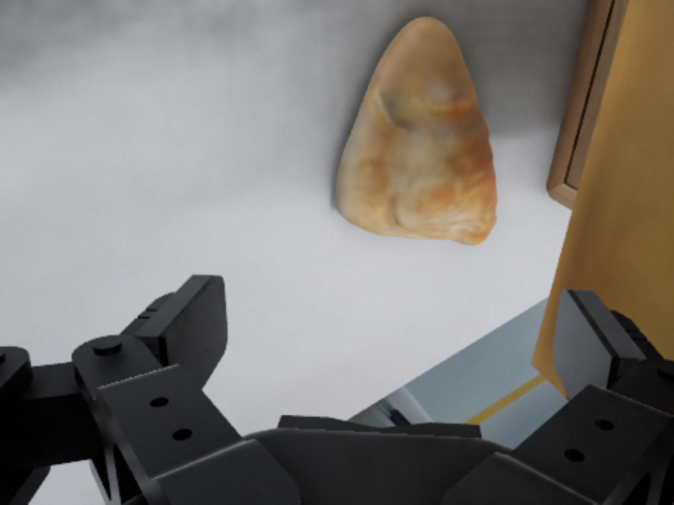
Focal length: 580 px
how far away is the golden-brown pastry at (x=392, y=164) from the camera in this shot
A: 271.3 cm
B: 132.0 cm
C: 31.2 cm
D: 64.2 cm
C
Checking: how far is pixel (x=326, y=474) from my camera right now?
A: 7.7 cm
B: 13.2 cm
A
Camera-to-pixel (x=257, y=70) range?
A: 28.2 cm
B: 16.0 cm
A
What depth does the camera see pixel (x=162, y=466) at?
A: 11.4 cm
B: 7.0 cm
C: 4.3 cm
B
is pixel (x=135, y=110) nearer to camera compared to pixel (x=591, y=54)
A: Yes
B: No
A
